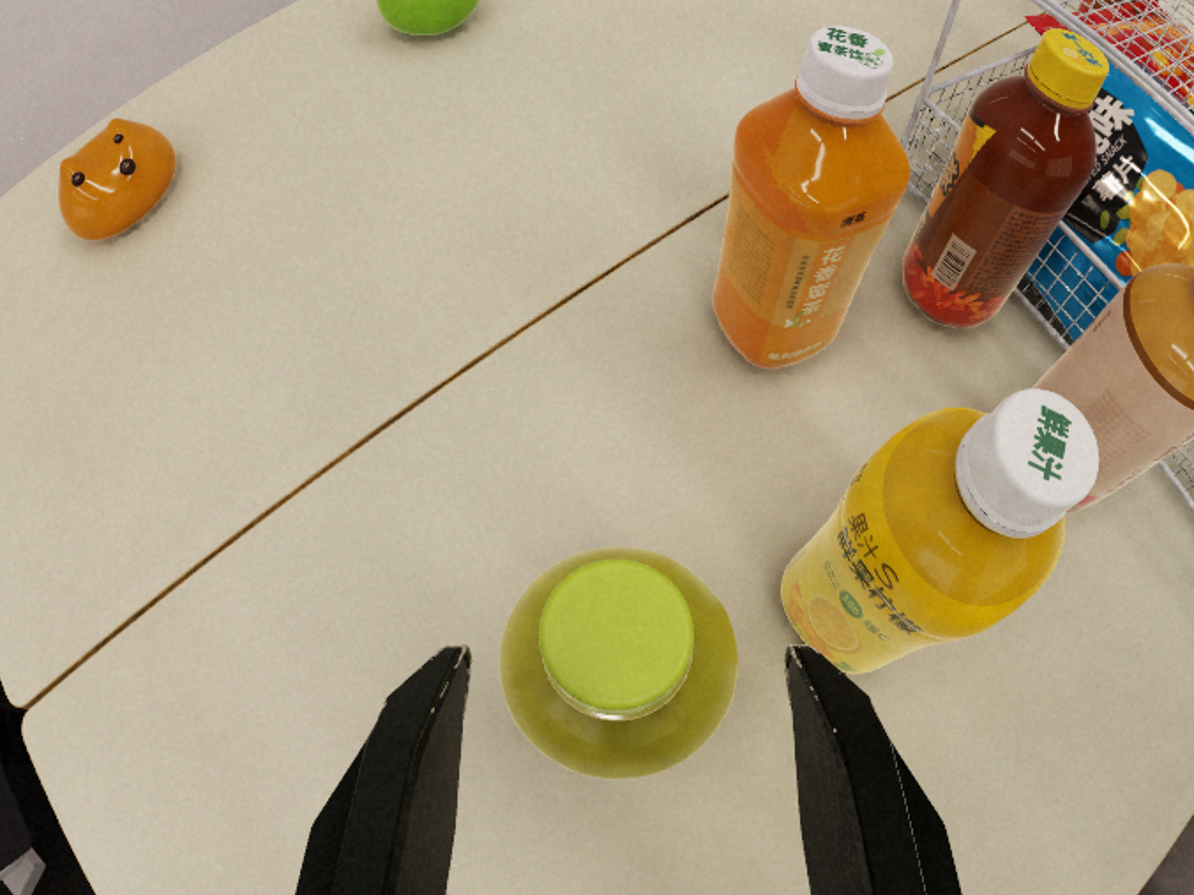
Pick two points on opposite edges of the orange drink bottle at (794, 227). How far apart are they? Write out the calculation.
True span ~ 5.9 cm
Endpoints: (727, 209), (874, 250)
Apparent span = sqrt((874 - 727)**2 + (250 - 209)**2) = 153 px
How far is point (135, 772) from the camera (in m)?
0.256
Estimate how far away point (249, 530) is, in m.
0.308
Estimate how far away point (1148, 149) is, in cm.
28.3
